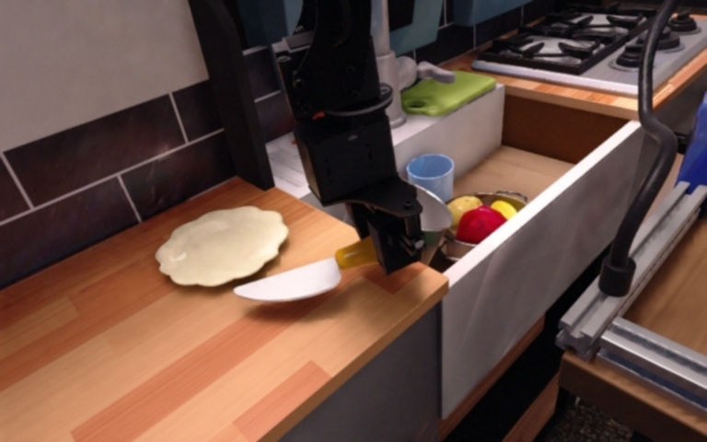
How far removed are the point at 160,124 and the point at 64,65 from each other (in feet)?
0.264

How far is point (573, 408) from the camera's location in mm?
811

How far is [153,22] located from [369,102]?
0.724 feet

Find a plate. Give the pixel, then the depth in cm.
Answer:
(237, 245), 37.2 cm

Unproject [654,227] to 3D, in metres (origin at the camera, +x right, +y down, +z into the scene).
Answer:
(0.195, 0.004, 0.319)

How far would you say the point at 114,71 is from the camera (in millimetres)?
363

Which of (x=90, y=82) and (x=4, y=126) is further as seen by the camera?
(x=90, y=82)

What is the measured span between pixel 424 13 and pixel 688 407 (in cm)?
47.6

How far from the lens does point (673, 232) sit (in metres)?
0.307

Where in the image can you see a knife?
(292, 284)

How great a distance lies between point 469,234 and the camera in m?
0.444

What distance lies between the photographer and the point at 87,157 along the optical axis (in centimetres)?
37.2

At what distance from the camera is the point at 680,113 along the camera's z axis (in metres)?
0.603

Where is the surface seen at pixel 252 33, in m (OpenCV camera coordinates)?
(-0.100, -0.186, 0.488)

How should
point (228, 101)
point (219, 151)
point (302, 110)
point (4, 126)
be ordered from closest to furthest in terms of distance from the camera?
point (302, 110) < point (4, 126) < point (228, 101) < point (219, 151)

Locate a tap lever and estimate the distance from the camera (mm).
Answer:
(411, 66), 520 mm

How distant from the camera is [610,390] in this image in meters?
0.250

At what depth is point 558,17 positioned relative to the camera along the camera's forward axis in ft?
2.329

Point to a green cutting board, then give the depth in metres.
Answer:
(431, 94), 0.569 metres

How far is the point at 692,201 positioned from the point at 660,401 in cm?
16.0

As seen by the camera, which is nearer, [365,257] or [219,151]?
[365,257]
